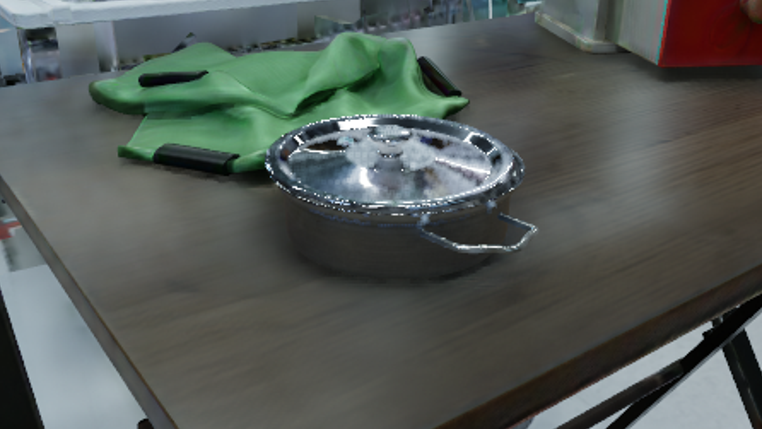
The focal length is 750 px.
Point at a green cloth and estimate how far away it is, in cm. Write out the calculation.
Position in the image: (188, 99)
Edges: (140, 123), (437, 66)
Size in the image = √((437 − 140)² + (123 − 66)²) = 302 px
True size ≈ 19.0 cm
Distance from the camera = focal length × true size / size in the image = 750 × 19.0 / 302 = 47.2 cm
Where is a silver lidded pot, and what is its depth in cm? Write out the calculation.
Position in the image: (322, 158)
Edges: (265, 162), (514, 162)
Size in the image = 514 − 265 = 249 px
True size ≈ 9.6 cm
Distance from the camera = focal length × true size / size in the image = 750 × 9.6 / 249 = 28.9 cm
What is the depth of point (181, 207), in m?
0.334
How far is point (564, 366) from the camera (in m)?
0.228
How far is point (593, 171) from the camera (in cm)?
37.3
